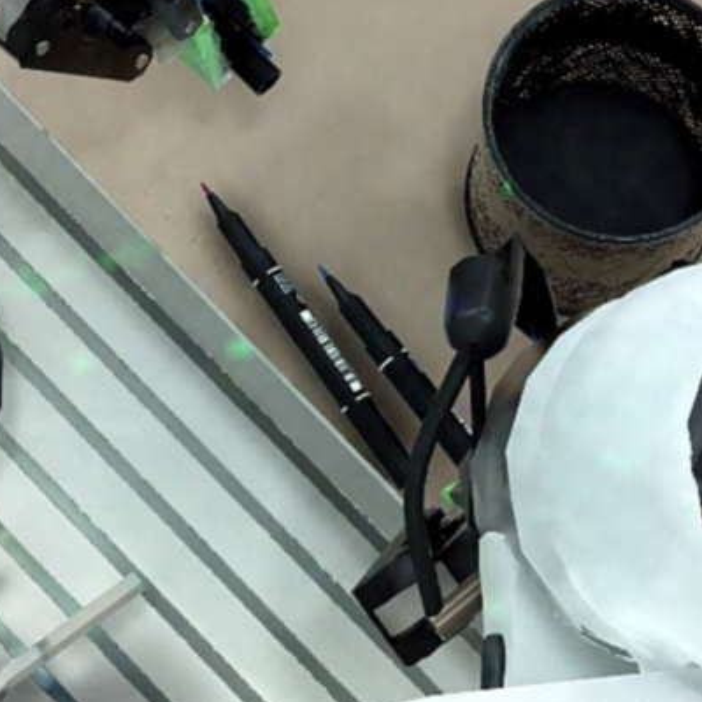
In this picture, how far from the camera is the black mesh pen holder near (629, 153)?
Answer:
0.940 m
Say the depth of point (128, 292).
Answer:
1.078 m
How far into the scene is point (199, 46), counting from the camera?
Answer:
0.859 m
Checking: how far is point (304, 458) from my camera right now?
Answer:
1.065 m
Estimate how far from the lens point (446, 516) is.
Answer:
0.844 m
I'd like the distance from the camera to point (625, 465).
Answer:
0.550 m
